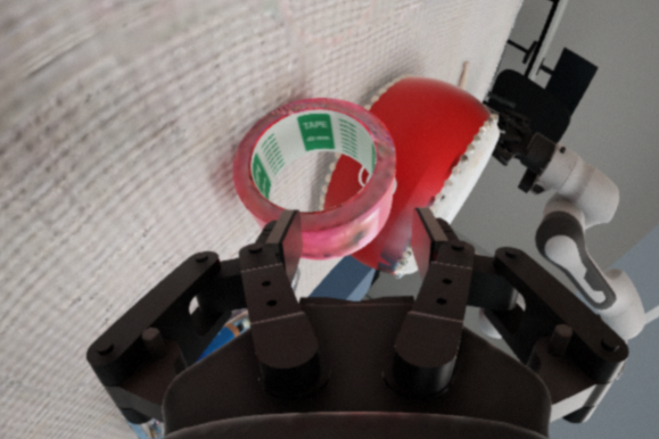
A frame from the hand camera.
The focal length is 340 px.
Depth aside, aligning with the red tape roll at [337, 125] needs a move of 1.4cm left and 3.4cm up.
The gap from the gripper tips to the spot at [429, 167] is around 15.9cm.
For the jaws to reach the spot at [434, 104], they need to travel 7.3cm right, 4.9cm up and 18.3cm forward.
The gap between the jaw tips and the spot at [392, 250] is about 17.9cm.
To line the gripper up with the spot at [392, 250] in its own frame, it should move 3.7cm right and 9.0cm down.
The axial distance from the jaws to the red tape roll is 10.4cm.
